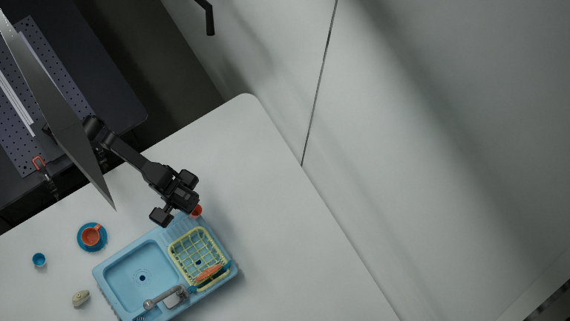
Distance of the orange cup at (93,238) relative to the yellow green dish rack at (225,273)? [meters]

Roughly 0.45 m

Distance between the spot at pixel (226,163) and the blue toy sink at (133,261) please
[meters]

Roughly 0.45 m

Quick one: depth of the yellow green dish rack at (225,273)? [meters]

Roughly 4.33 m

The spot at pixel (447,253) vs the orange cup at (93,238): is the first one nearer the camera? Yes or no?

Yes

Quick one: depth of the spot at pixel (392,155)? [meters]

Roughly 3.36 m

